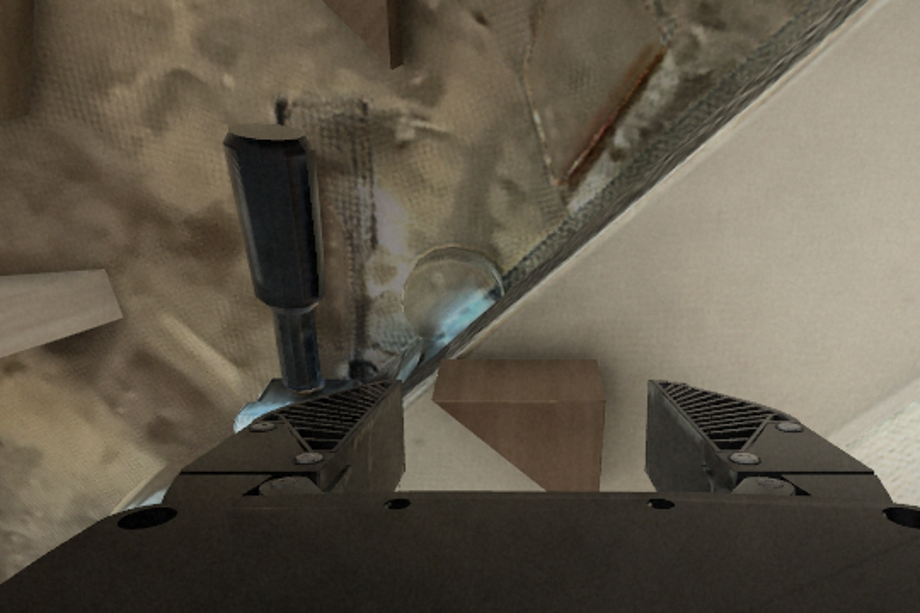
Tell me if the tool tip is pointed at point <419, 309> with no more than 3 centimetres of miss. (yes/no)

No.

whats the distance to the pale triangle at <5, 319> from the gripper fingers
Round it. Spell it out.

Twenty-two centimetres.

If we only count the gripper's forward direction, how far is point <868, 370> from the fingertips? Round it. Spell it out.

Two centimetres.

Left or right: which way must the jaws travel to line up with point <632, 474>?

Right.

In the photo, does point <868, 370> appear to the left of the hand? (yes/no)

No.

